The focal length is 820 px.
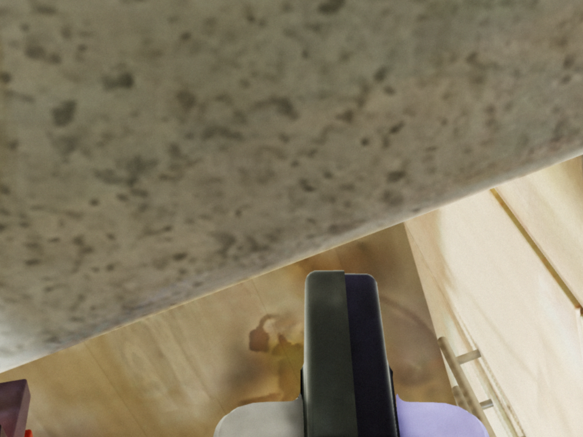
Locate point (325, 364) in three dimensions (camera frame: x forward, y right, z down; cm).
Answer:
(11.5, 0.5, 2.1)

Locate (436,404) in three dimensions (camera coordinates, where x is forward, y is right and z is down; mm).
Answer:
(113, 20, 26)

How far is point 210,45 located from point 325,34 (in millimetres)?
32

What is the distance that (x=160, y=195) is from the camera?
9.71 inches

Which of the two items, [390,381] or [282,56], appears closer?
[390,381]

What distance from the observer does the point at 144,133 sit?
234 millimetres

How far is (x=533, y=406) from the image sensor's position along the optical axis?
718 millimetres

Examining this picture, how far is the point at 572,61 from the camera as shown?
248 mm

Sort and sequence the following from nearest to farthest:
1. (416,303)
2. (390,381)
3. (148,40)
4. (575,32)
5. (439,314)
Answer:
(390,381)
(148,40)
(575,32)
(439,314)
(416,303)

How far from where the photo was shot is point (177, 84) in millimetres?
228

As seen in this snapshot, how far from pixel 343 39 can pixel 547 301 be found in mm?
351

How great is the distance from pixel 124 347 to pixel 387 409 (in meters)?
1.36

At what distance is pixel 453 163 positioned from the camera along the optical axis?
0.26m

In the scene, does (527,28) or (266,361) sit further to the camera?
(266,361)

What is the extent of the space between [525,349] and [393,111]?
18.27 inches

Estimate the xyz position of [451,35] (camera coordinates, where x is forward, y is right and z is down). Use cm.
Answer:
(23.5, 4.6, -5.3)

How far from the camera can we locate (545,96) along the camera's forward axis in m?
0.25

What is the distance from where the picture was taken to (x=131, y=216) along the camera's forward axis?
24.9 centimetres

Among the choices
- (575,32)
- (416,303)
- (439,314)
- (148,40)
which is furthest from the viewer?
(416,303)

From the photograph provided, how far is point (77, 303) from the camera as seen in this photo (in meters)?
0.26

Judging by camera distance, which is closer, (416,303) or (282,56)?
(282,56)

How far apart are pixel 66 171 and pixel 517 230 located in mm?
371

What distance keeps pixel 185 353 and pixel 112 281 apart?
1.22 metres
